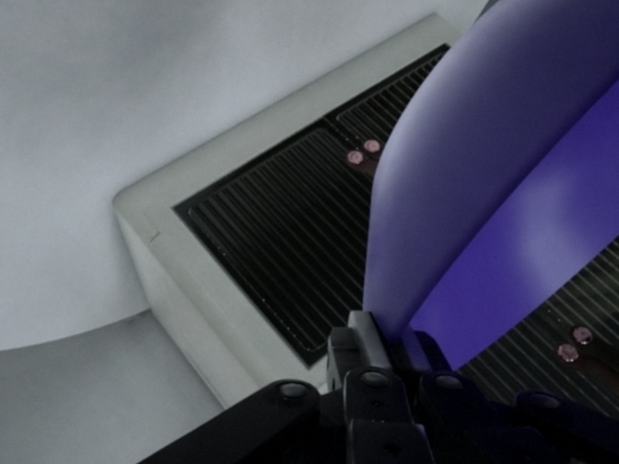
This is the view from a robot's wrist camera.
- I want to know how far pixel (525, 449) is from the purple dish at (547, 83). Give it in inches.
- 2.7in
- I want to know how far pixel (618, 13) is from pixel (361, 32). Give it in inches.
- 22.0in
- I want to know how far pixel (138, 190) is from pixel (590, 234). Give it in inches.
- 15.8in
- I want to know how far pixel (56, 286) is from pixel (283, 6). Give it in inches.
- 14.3in
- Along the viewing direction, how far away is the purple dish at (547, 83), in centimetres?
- 11.6cm
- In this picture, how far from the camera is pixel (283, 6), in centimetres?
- 52.2cm
